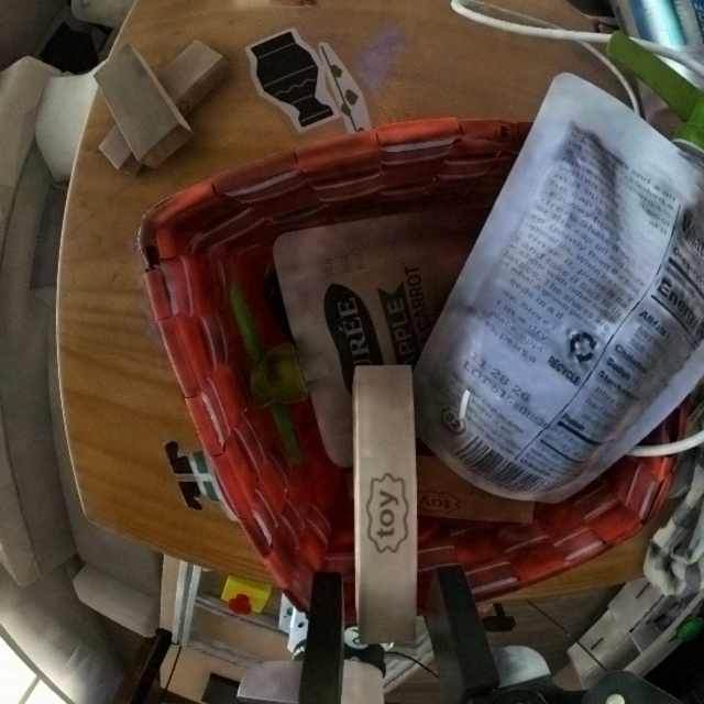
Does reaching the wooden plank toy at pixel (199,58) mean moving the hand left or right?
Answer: My answer: left.
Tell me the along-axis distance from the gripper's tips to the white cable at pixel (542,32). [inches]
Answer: The white cable at pixel (542,32) is 1.0 inches ahead.
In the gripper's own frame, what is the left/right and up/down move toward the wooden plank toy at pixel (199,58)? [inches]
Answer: In the gripper's own frame, pointing the fingers straight at the wooden plank toy at pixel (199,58) calls for a shift of 3.3 inches to the left and 7.6 inches up.
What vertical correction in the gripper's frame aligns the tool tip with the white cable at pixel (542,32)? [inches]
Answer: In the tool frame, the vertical correction needed to align with the white cable at pixel (542,32) is 6.5 inches up.
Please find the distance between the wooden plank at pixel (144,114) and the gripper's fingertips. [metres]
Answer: 0.197 metres away.
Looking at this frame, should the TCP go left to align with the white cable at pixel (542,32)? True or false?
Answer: False.
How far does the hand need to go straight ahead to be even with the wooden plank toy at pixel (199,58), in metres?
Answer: Roughly 0.080 metres.
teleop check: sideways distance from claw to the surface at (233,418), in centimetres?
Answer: 4.3 centimetres to the left to line up with the surface at (233,418).
